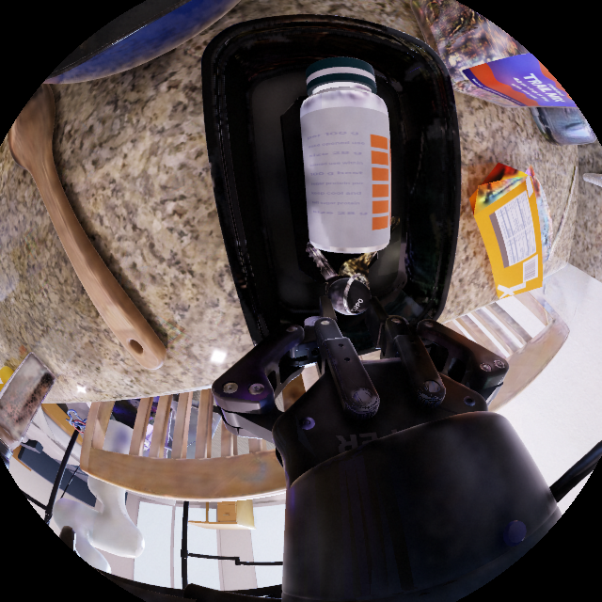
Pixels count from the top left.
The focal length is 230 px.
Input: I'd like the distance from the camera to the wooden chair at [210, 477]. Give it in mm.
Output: 245 millimetres
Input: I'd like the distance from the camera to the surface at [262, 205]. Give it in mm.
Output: 144 millimetres
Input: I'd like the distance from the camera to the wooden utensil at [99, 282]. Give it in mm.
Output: 129 millimetres
